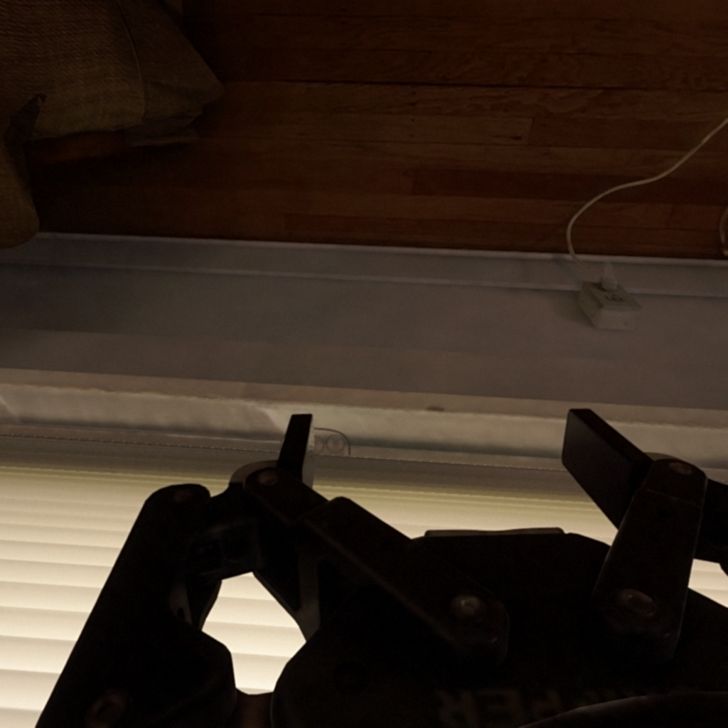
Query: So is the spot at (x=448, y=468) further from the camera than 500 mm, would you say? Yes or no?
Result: no
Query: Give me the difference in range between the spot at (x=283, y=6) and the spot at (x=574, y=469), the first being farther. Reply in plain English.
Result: Depth-wise, the spot at (x=283, y=6) exceeds the spot at (x=574, y=469) by 710 mm.
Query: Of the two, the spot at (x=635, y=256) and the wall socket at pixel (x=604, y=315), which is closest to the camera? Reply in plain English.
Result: Between the spot at (x=635, y=256) and the wall socket at pixel (x=604, y=315), the one closer to the camera is the wall socket at pixel (x=604, y=315).
